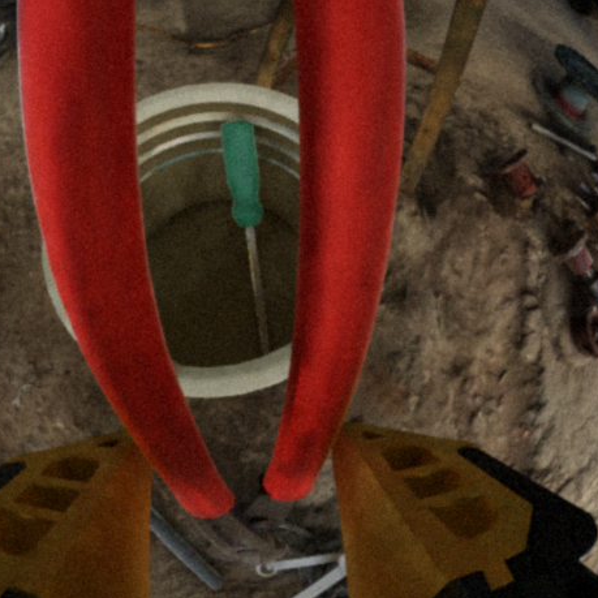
Prompt: What depth does the camera see the shiny metal fitting at (0, 55) at?
Response: 58.5cm

Prompt: What depth does the camera see the silver ring spanner at (310, 594) at?
Response: 37.8cm

Prompt: What depth does the camera see the red handled pliers at (77, 71) at?
Response: 2.5cm

Prompt: What depth does the camera see pixel (456, 29) at?
Response: 32.2cm

Prompt: What depth does the camera see pixel (186, 89) at?
Response: 27.8cm

